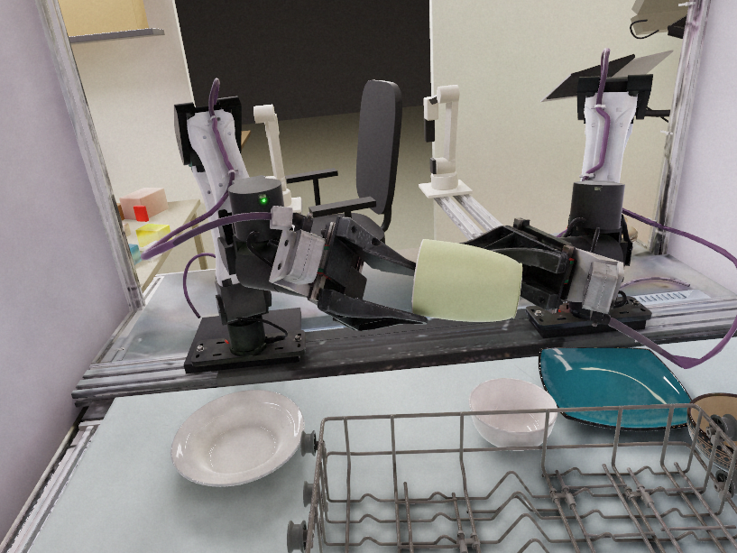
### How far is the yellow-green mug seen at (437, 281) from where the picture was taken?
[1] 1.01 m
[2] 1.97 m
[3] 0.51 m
3

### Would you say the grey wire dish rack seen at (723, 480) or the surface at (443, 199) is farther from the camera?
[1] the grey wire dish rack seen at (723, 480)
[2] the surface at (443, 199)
2

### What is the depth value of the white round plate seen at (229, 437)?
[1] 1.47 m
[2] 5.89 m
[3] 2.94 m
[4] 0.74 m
4

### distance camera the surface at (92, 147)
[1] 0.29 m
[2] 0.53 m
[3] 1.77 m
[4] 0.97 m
4

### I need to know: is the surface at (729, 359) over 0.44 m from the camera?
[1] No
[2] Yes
2

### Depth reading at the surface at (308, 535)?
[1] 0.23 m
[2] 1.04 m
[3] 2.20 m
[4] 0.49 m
4

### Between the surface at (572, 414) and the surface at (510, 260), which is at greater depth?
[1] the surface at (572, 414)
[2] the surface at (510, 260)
1

